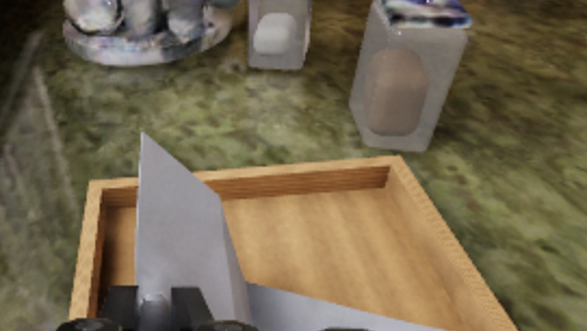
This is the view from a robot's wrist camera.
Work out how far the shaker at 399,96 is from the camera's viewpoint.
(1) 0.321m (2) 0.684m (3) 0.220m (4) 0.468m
1
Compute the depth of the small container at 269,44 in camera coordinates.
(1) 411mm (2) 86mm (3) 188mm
1
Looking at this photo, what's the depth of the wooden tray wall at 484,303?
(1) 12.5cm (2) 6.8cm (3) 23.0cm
3
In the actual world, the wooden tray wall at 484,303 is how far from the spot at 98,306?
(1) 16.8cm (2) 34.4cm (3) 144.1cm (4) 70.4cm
1
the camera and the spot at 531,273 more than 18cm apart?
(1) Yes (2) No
1
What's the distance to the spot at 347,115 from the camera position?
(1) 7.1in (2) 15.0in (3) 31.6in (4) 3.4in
2
